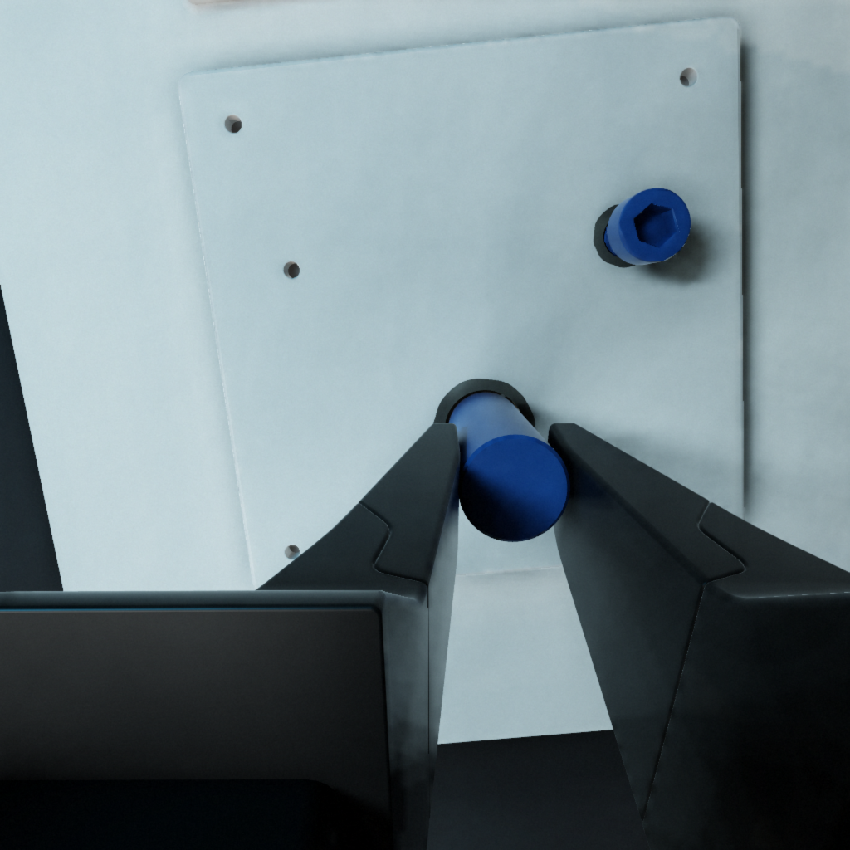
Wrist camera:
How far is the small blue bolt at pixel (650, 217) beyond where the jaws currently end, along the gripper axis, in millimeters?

The small blue bolt at pixel (650, 217) is 25 mm ahead.

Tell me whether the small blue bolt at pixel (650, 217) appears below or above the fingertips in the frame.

In the frame, the small blue bolt at pixel (650, 217) is above the fingertips.

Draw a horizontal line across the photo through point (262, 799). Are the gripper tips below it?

No.

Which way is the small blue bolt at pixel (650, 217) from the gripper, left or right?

I'd say right.

